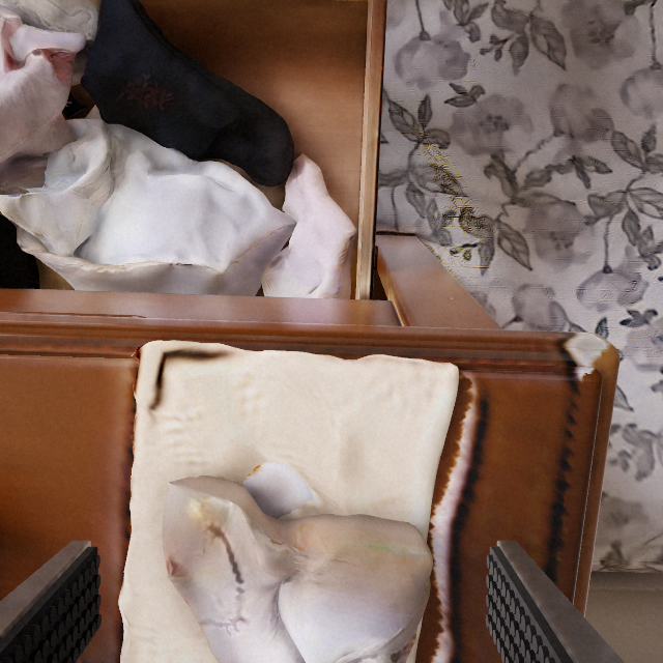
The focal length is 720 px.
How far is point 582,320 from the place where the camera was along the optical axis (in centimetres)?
75.5

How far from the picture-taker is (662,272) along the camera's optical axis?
0.743m

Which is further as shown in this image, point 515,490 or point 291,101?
point 291,101

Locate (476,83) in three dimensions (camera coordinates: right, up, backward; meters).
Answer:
(0.140, 0.240, -0.701)

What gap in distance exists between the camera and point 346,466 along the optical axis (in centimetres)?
24.4

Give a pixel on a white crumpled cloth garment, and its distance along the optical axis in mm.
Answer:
(66, 205), 487 mm

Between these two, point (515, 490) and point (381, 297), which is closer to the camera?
point (515, 490)

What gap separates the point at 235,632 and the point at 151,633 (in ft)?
0.137

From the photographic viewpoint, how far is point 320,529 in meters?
0.241

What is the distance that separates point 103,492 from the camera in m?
0.256

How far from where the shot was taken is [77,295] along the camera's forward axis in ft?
1.489

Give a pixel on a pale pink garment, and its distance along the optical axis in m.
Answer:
(307, 277), 0.517 m

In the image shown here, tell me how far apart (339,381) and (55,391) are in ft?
0.318

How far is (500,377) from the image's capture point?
0.805ft

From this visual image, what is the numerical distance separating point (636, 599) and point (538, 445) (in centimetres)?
68.3

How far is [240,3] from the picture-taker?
0.522m

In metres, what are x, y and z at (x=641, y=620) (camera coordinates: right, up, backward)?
(0.335, -0.311, -0.781)

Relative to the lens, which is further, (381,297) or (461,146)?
(461,146)

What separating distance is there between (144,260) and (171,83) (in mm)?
119

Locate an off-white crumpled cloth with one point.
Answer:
(368, 567)
